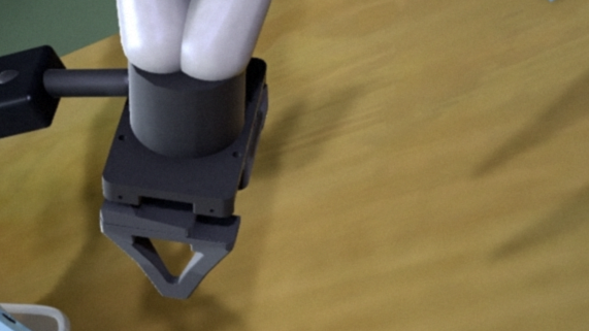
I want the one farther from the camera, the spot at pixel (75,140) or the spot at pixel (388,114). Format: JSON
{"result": "spot at pixel (75,140)"}
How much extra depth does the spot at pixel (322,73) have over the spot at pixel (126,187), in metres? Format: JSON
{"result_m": 0.291}
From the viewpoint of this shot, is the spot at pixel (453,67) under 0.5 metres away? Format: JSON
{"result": false}
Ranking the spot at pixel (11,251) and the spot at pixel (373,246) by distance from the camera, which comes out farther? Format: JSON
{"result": "spot at pixel (11,251)"}
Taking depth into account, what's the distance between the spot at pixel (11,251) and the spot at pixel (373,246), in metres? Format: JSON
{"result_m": 0.327}
